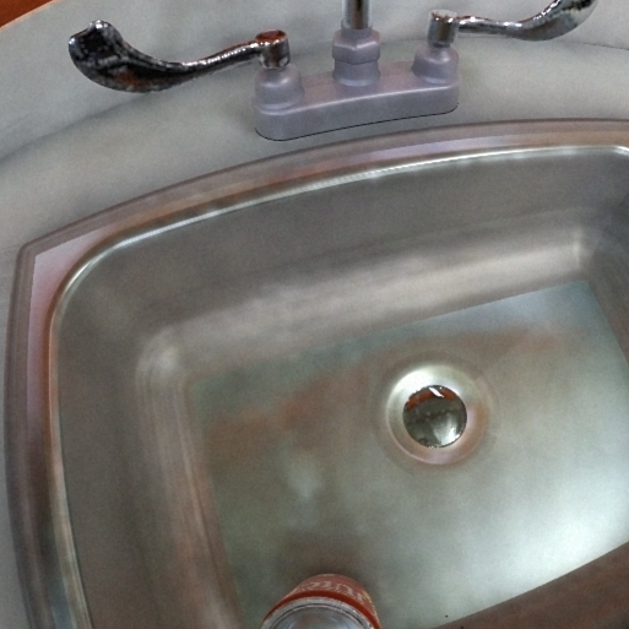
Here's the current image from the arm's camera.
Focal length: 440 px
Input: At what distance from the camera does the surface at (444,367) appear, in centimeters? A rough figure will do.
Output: About 30cm.
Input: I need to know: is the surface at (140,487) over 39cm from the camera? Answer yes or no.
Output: No.
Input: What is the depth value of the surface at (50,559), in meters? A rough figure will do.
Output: About 0.16m.
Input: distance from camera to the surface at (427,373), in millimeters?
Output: About 304mm.
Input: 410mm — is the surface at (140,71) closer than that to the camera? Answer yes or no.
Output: Yes.
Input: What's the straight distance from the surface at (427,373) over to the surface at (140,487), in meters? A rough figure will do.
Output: About 0.21m.
